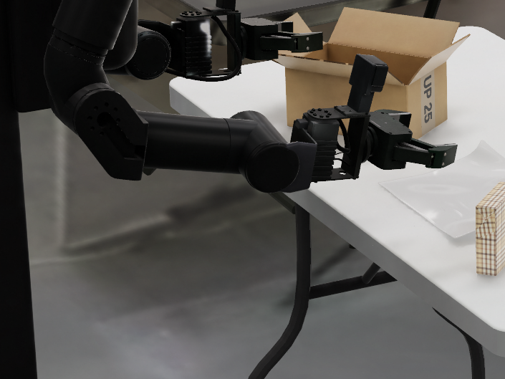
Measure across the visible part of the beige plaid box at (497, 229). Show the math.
Physical size ≈ 13.1 cm
Opposite edges: (497, 183), (497, 273)
Apparent size = 273 - 183 = 90 px
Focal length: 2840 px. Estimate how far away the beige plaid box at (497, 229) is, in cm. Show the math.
Distance from the camera = focal length × physical size / apparent size = 2840 × 13.1 / 90 = 413.4 cm
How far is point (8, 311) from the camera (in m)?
3.969
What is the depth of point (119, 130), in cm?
369.7
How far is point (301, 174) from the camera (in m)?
3.818
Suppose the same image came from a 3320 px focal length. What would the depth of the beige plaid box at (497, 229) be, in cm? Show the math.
Distance from the camera = focal length × physical size / apparent size = 3320 × 13.1 / 90 = 483.2 cm
